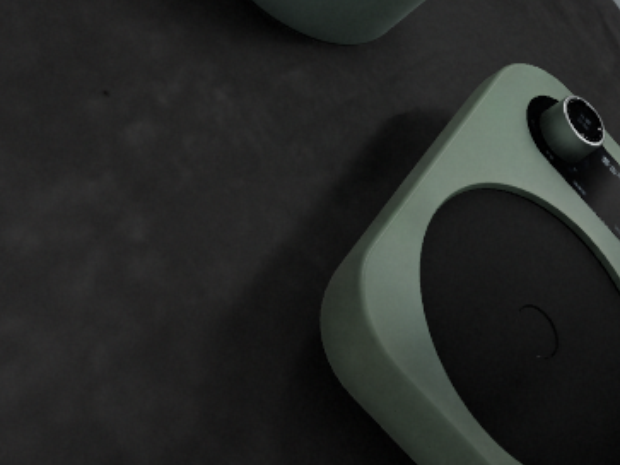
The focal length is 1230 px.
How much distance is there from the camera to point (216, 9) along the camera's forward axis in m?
0.639

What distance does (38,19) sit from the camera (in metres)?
0.564

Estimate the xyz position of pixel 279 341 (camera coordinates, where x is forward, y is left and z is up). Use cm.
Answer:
(56.6, 1.4, -5.0)

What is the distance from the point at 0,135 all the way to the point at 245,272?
0.127 meters

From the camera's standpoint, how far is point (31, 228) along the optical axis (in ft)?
1.683

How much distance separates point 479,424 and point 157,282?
0.503 ft

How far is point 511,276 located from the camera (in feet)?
1.978

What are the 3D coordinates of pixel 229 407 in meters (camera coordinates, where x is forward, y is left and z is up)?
(0.533, 0.034, -0.075)

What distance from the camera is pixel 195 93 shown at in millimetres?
604

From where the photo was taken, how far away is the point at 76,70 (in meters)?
0.564

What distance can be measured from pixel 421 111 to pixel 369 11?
0.077 metres

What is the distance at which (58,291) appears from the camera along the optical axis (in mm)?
508

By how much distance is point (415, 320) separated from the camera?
54.1 centimetres

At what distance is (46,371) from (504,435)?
20.4 cm

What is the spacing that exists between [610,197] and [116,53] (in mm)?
283

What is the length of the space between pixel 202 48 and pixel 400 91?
135 mm

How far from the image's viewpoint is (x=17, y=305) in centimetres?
49.4

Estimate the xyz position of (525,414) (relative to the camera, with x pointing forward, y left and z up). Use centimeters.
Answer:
(56.4, -9.9, -8.4)
